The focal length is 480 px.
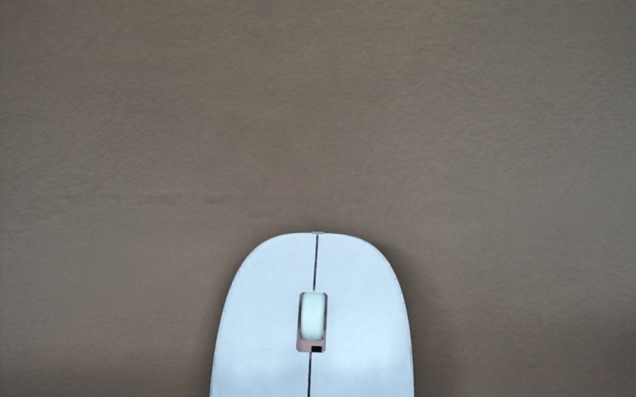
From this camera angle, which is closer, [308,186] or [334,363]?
[334,363]

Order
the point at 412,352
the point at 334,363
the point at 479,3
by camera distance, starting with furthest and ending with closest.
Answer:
the point at 479,3, the point at 412,352, the point at 334,363

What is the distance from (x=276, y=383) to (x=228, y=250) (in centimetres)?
5.4

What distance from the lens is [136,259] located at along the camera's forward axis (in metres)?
0.176

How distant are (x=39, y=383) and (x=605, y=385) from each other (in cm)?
19.1

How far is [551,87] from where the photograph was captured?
18.0 centimetres

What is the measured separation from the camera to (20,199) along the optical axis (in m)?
0.184

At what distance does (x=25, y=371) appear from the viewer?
0.170m

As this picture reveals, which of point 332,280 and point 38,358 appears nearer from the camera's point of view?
point 332,280

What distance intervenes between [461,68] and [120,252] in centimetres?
14.4

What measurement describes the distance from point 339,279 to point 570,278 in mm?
81

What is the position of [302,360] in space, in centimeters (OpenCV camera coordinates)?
(-0.4, 4.7, 13.9)

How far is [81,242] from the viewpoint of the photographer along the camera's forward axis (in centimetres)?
17.9

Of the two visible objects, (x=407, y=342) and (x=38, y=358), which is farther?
(x=38, y=358)

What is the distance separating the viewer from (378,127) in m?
0.181

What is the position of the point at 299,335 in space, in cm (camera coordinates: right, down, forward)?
(-0.5, 4.1, 14.3)

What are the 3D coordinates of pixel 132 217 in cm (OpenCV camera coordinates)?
(-6.9, 0.7, 18.0)

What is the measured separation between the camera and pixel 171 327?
17.0 centimetres

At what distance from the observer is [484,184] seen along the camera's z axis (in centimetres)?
17.4

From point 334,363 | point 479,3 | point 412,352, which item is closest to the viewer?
point 334,363

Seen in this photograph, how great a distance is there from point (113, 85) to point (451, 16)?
13.5cm

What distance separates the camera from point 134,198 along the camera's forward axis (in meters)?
0.181

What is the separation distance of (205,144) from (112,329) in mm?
74
